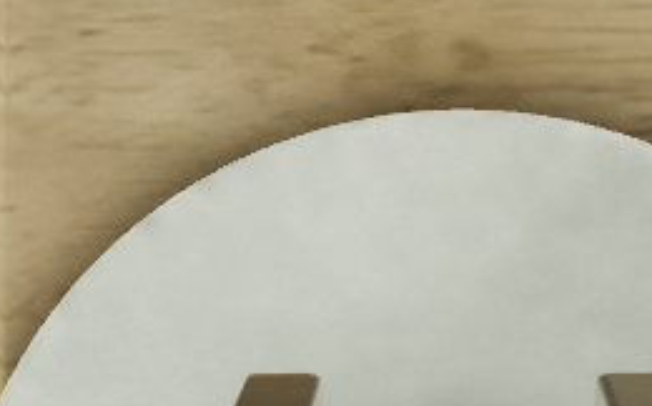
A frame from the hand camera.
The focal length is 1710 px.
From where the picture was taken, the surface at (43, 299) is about 0.307 m away.
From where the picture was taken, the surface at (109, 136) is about 0.302 m away.
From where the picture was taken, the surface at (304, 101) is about 0.298 m away.
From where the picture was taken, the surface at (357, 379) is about 0.300 m away.
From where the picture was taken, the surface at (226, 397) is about 0.301 m away.
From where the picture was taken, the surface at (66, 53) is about 0.300 m away.
